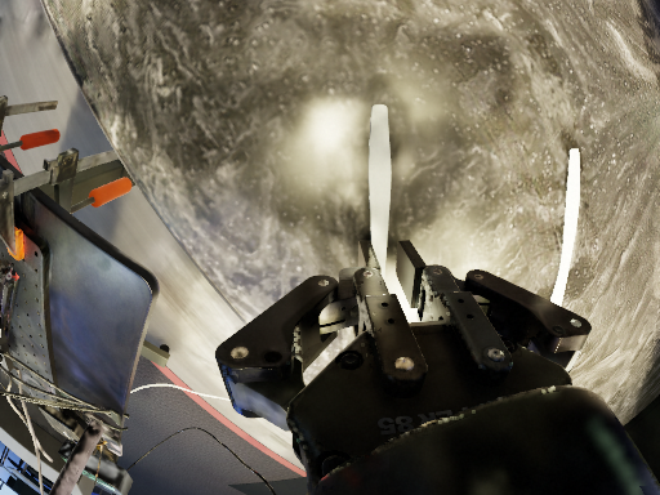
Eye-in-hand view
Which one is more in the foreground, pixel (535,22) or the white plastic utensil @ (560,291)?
pixel (535,22)

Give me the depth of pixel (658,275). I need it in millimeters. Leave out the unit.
184

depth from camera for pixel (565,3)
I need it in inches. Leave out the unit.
4.1

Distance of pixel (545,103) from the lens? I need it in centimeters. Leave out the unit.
13.3

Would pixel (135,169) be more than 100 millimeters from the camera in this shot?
yep

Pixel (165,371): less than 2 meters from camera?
yep

